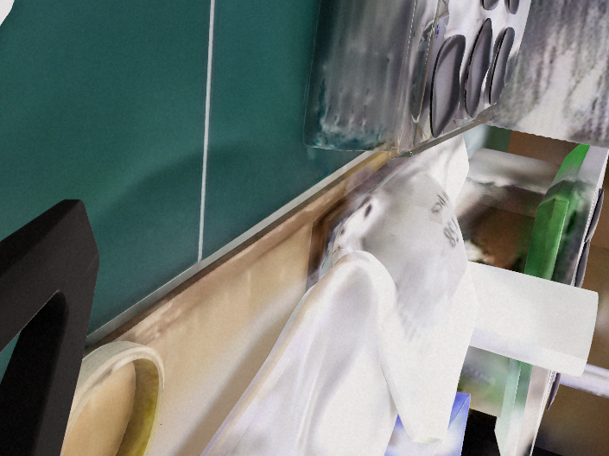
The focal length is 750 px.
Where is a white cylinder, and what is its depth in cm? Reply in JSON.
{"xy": [543, 339], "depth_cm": 86.1}
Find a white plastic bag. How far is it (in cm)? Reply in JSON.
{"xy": [416, 294], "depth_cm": 62.1}
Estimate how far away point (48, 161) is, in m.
0.31
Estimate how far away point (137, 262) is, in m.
0.39
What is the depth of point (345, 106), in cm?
53.5
